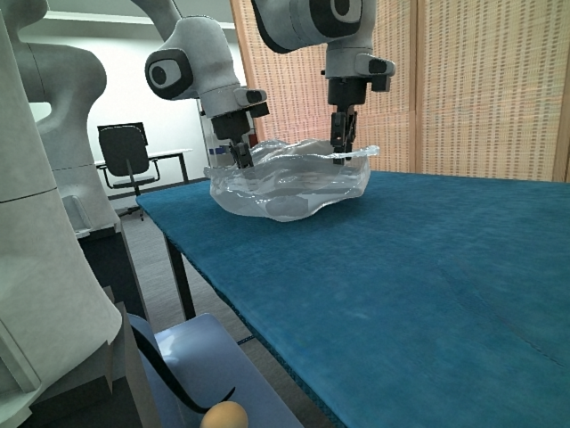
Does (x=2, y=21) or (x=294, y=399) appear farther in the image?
(x=294, y=399)

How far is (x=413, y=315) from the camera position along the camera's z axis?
270 mm

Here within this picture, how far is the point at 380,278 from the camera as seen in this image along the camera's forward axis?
1.106 ft

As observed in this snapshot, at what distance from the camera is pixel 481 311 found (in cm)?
26.3

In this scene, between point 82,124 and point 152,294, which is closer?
point 82,124

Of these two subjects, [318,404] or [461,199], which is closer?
[318,404]

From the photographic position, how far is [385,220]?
519 millimetres

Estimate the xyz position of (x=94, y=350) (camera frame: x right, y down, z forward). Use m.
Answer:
(-0.160, 0.115, 0.251)

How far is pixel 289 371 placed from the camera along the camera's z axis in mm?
247

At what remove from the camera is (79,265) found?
26.1cm

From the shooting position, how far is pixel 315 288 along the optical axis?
1.097ft

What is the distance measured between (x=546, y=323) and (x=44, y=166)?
424 mm

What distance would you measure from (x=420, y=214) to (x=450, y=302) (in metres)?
0.274

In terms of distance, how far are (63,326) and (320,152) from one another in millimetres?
499

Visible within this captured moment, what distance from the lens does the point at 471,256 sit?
360mm

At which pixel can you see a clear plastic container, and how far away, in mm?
(305, 188), 527 mm

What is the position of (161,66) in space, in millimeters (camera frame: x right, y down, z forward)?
(-232, -277, 561)

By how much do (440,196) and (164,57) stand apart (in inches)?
23.82
